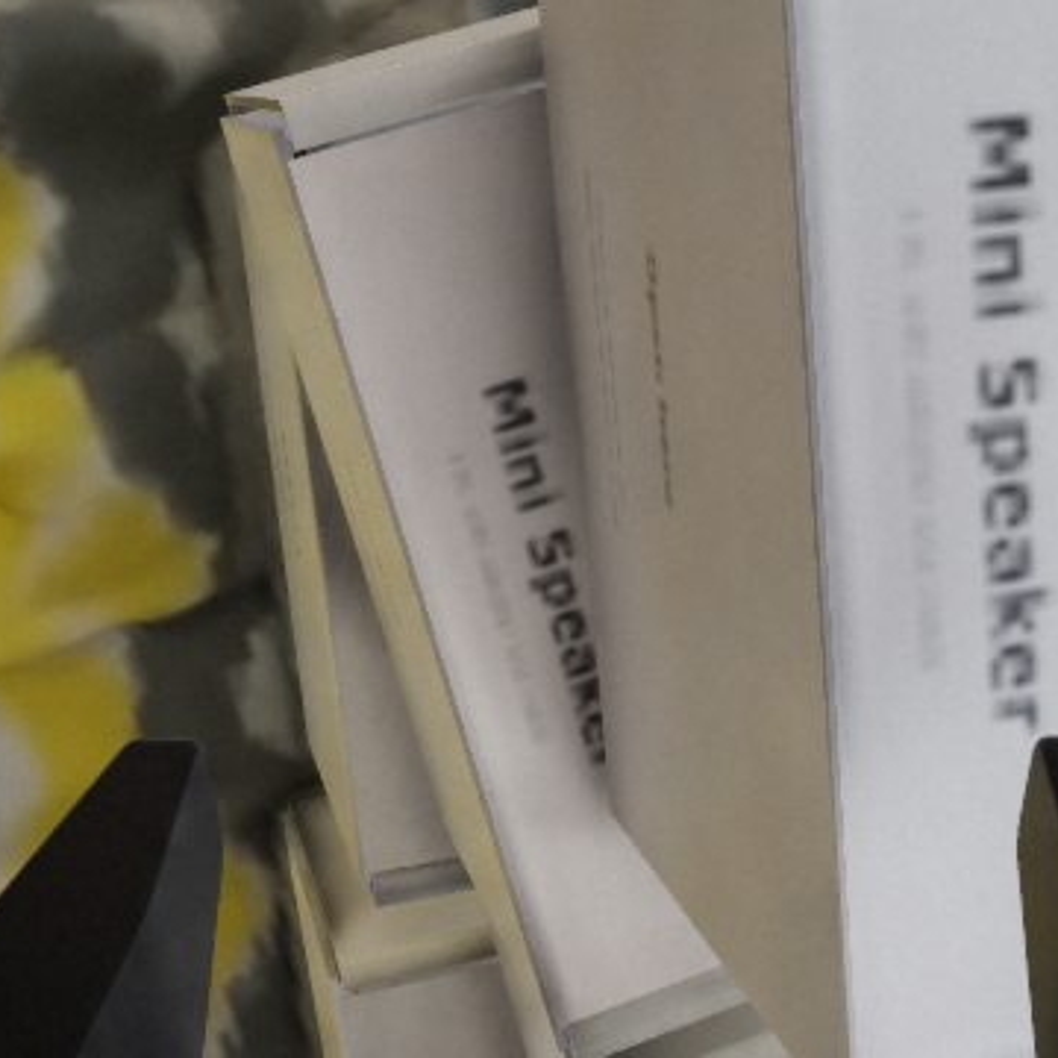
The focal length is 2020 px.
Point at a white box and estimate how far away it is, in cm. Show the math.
Pixel: (456, 263)
Opposite edges: (375, 53), (652, 1037)
Apparent span = √((652 − 375)² + (1037 − 53)²) = 1022 px
Actual span ≈ 13.1 cm
Distance from the camera = focal length × actual span ÷ apparent span = 2020 × 13.1 ÷ 1022 = 25.9 cm
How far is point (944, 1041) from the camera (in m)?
0.178
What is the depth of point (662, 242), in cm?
19.7
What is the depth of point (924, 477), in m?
0.166
